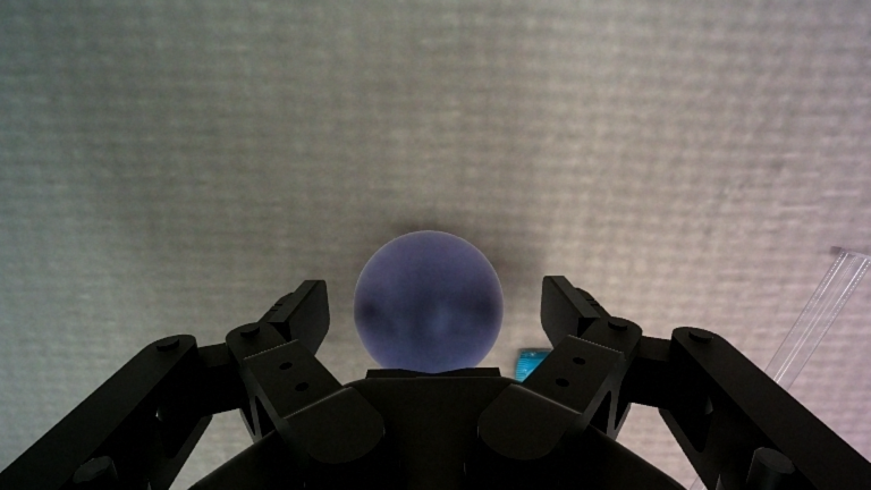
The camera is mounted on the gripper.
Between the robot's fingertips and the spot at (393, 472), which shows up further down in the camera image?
The spot at (393, 472)
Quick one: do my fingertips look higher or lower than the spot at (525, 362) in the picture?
Higher
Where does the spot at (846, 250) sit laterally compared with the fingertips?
Right: 20.0cm
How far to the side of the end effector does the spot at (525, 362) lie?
Right: 4.9cm
